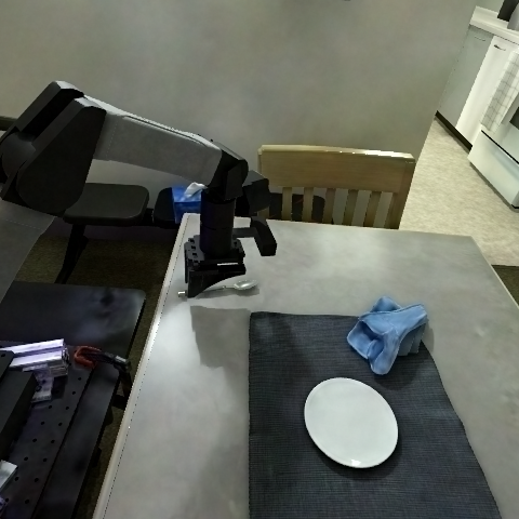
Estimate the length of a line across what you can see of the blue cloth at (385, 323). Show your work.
Real size ≈ 11.0 cm
Endpoints: (372, 308), (411, 352)
Apparent size = √((411 - 372)² + (352 - 308)²) = 59 px
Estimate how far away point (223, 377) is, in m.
0.638
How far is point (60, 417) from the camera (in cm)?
57.7
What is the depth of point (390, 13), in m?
1.427
